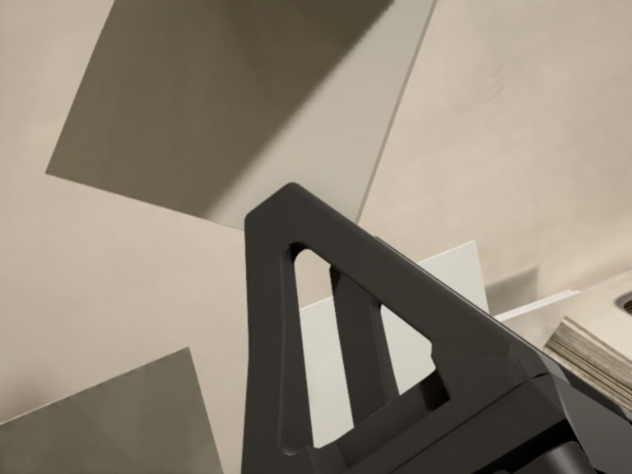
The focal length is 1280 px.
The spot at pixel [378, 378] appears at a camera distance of 12.2 inches.
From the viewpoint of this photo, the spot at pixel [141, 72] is 14.0 inches away.
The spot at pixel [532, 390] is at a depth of 8.9 inches.
